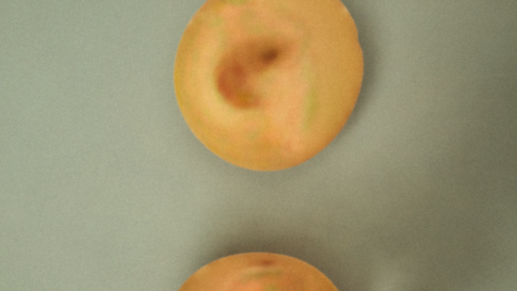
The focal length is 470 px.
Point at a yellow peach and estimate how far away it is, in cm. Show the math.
Location: (284, 72)
Endpoints: (174, 85), (361, 85)
Size in pixels = 361 - 174 = 187 px
Real size ≈ 8.6 cm
Depth = focal length × real size / size in pixels = 470 × 8.6 / 187 = 21.6 cm
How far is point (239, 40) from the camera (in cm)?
20.1
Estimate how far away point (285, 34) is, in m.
0.201
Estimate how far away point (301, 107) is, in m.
0.203
